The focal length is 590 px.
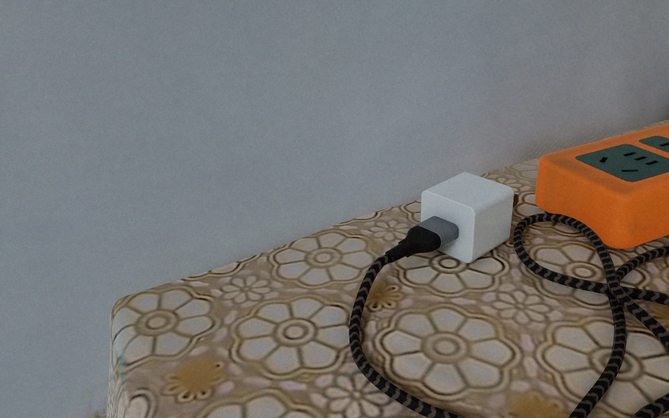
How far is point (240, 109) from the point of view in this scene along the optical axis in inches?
10.73

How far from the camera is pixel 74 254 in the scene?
0.258m

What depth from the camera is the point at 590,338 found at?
0.688 feet

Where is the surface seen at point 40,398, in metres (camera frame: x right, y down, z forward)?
(-0.136, 0.088, 0.275)

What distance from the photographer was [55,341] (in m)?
0.269

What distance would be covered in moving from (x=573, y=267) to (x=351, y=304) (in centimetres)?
9.6

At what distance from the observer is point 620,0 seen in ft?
1.235

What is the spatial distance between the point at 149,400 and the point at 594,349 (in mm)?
151

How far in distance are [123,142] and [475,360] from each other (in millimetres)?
166

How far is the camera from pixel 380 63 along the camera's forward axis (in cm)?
30.2

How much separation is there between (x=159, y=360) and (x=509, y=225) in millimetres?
157

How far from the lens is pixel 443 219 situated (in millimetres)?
255

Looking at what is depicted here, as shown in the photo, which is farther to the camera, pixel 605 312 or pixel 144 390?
pixel 605 312

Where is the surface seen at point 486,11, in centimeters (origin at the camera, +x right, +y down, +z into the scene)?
(8.3, -10.8, 32.4)

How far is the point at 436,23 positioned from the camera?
0.311m

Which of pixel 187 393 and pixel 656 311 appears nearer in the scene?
pixel 187 393

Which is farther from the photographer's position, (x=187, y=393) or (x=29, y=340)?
(x=29, y=340)
